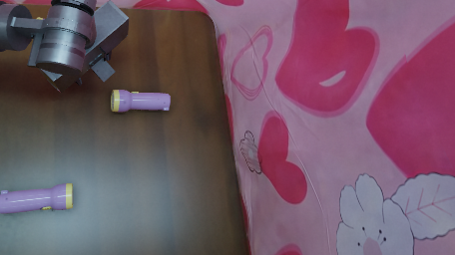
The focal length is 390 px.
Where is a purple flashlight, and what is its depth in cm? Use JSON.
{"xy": [147, 103], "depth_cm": 80.9}
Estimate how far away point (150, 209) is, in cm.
77.3
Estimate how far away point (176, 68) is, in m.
0.898
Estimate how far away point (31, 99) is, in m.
0.771
